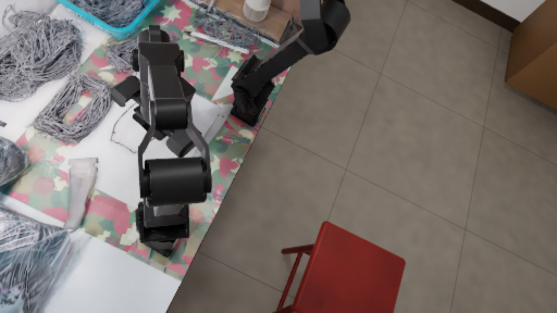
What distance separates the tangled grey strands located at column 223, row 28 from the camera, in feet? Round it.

~4 ft

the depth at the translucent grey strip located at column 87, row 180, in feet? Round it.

~3 ft

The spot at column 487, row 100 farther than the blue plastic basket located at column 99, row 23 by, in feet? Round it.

~5 ft

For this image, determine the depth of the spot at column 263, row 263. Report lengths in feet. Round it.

~5 ft

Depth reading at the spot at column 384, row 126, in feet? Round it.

~7 ft

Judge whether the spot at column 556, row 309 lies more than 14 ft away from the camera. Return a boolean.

false

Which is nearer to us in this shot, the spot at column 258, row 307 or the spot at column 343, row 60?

the spot at column 258, row 307

